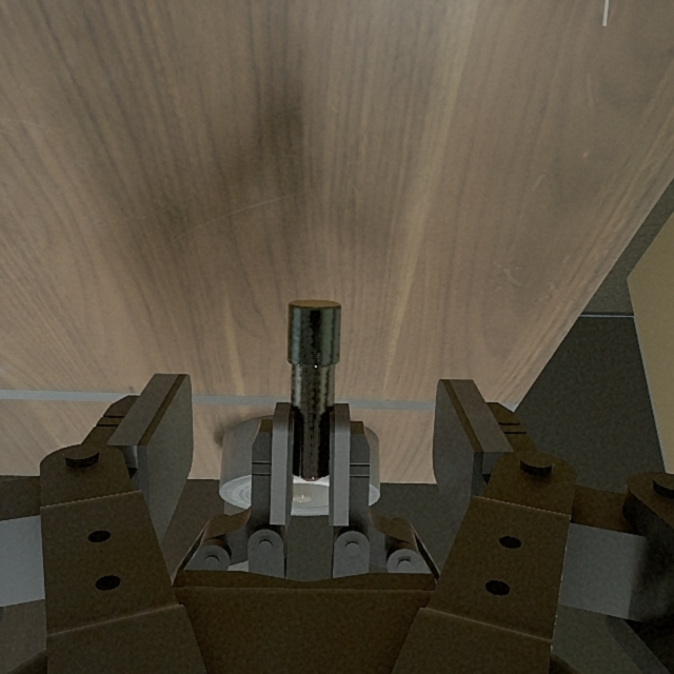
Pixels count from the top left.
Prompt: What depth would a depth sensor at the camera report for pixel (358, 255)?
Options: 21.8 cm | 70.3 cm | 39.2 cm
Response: 39.2 cm

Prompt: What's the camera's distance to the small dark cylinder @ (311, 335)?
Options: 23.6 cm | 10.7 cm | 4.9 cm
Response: 23.6 cm

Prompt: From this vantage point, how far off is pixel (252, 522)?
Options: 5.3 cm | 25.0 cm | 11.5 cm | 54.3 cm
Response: 25.0 cm

